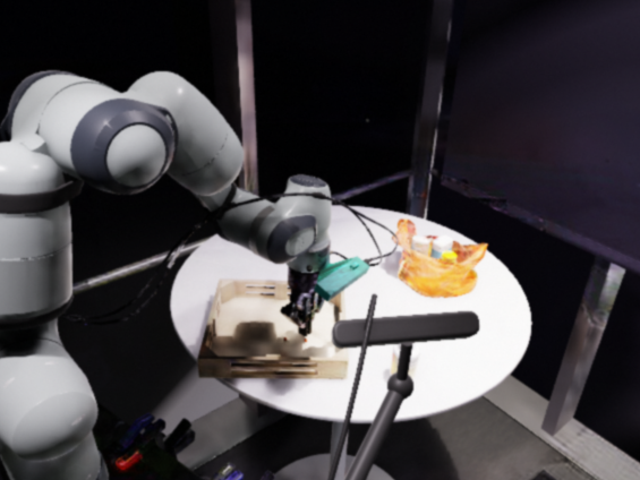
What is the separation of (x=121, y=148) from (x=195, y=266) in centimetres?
92.2

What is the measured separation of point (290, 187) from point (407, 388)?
455mm

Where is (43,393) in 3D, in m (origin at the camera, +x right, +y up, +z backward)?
(-0.309, -0.172, -0.651)

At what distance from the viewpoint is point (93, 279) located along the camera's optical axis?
1.704 metres

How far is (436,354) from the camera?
122.6 cm

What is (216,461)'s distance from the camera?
2.249 metres

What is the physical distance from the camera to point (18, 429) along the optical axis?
63.6 centimetres

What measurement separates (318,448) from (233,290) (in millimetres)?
1202

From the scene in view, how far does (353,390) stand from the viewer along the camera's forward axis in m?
0.562

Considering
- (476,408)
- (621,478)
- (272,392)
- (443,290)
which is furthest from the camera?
(476,408)

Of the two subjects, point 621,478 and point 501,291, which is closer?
point 501,291

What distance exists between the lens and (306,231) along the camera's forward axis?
980 millimetres

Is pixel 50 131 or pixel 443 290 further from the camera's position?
pixel 443 290

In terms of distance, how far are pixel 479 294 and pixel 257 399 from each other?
653 millimetres

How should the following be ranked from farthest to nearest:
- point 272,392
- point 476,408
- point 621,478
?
point 476,408, point 621,478, point 272,392

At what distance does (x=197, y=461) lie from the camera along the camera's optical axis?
2.236 m

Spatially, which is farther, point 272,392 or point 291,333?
point 291,333

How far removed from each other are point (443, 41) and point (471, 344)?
1331 millimetres

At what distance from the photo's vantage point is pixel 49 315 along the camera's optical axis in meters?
0.672

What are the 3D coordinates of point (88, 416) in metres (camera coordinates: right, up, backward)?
(-0.271, -0.207, -0.679)

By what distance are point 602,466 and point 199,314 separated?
6.017ft

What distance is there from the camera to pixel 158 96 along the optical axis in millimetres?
694

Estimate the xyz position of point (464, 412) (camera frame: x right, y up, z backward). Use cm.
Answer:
(64.9, -77.4, -245.9)
